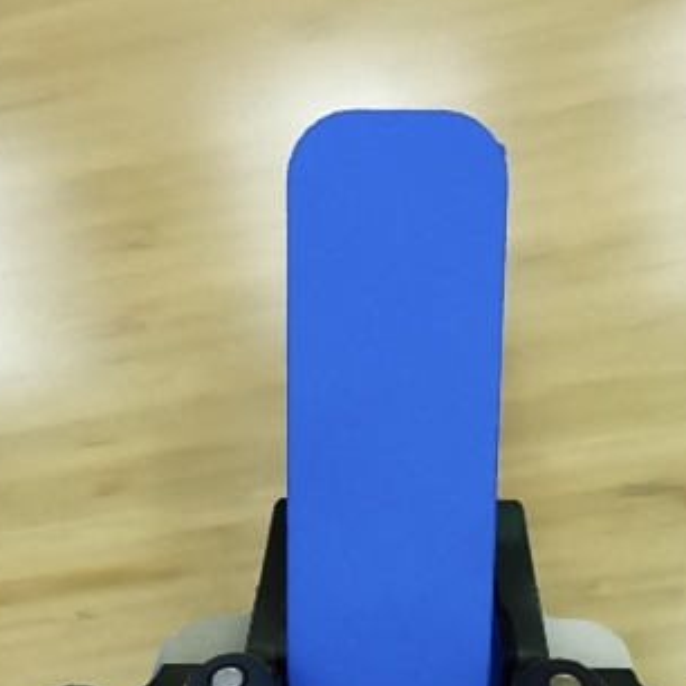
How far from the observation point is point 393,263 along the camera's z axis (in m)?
0.097

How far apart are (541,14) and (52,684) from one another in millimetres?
250

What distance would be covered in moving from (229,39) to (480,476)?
0.579 ft

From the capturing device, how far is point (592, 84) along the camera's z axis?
217mm

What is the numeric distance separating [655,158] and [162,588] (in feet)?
0.640

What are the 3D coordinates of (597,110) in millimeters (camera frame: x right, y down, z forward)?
(73, -64, 217)

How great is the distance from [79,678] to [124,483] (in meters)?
0.066

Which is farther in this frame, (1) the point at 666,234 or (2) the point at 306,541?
(1) the point at 666,234

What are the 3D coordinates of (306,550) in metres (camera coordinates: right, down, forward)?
(-0.005, 0.028, 0.097)

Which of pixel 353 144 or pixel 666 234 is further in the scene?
pixel 666 234

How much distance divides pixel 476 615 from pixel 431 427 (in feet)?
0.087

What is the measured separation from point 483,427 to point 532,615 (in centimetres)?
3.3

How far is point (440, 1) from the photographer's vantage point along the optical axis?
0.223 meters

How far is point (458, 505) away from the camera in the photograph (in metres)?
0.095

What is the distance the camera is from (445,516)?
95 millimetres

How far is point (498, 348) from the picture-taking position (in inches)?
3.74

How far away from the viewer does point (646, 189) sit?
21.4 centimetres

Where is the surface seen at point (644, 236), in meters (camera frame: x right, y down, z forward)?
(0.087, -0.030, 0.214)

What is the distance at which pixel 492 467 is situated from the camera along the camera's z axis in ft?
0.311

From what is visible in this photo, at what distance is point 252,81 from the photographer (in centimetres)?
22.9

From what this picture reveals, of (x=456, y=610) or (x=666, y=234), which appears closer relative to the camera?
(x=456, y=610)
